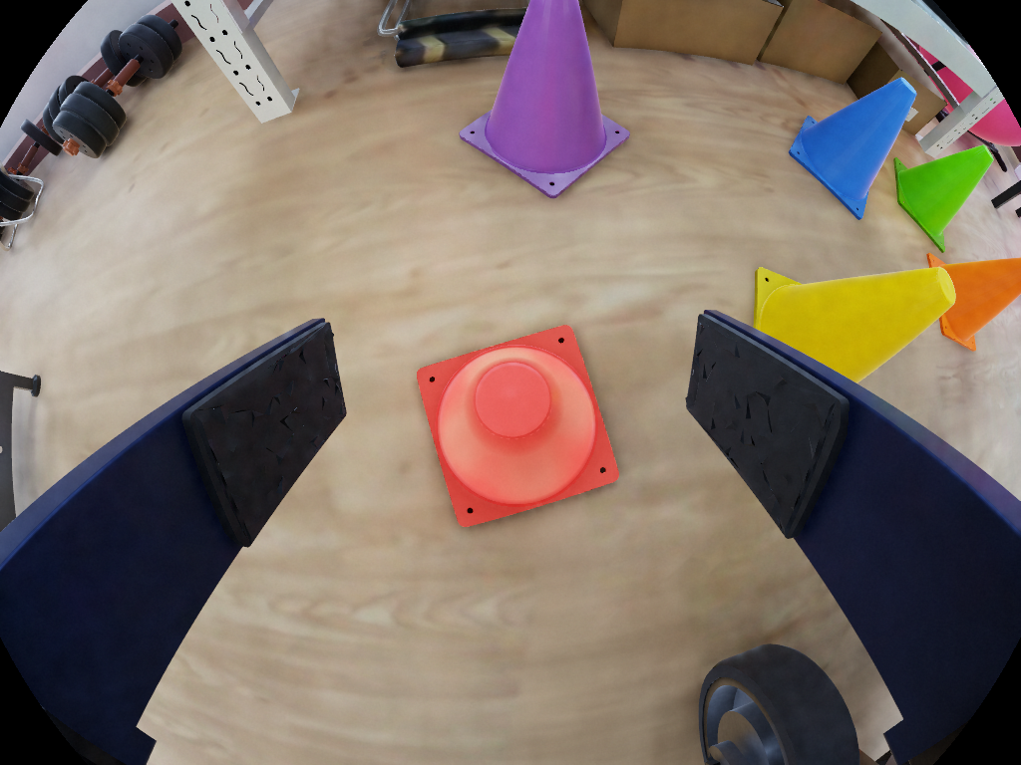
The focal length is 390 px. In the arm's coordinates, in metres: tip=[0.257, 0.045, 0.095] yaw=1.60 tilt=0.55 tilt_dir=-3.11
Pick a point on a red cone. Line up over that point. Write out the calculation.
Red cone: at (495, 400)
Going straight down, the gripper lands at: (516, 387)
Gap right in the picture ≈ -0.007 m
Gap up in the picture ≈ -0.004 m
Picture right, in the arm's axes = (cos(yaw), sin(yaw)) = (cos(1.60), sin(1.60)) = (-0.029, 1.000)
Picture up, in the arm's axes = (-sin(yaw), cos(yaw)) = (-1.000, -0.029)
Move = gap right × picture right + gap up × picture up = -0.007 × (-0.029, 1.000) + (-0.004) × (-1.000, -0.029) = (0.004, -0.007) m
Goal = tip + move = (0.257, 0.045) + (0.004, -0.007) = (0.261, 0.038) m
Distance to move = √(0.004² + (-0.007)²) = 0.008 m
Lined up to begin with (within 0.02 m)? 0.008 < 0.02, so yes
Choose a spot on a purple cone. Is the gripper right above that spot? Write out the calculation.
Purple cone: at (559, 122)
Going straight down, the gripper lands at: (516, 387)
Gap right in the picture ≈ 0.041 m
Gap up in the picture ≈ 0.242 m
Picture right, in the arm's axes = (cos(yaw), sin(yaw)) = (cos(1.60), sin(1.60)) = (-0.029, 1.000)
Picture up, in the arm's axes = (-sin(yaw), cos(yaw)) = (-1.000, -0.029)
Move = gap right × picture right + gap up × picture up = 0.041 × (-0.029, 1.000) + 0.242 × (-1.000, -0.029) = (-0.243, 0.034) m
Goal = tip + move = (0.257, 0.045) + (-0.243, 0.034) = (0.014, 0.079) m
Distance to move = √((-0.243)² + 0.034²) = 0.245 m
Lined up (within 0.02 m)? 0.245 ≥ 0.02, so no
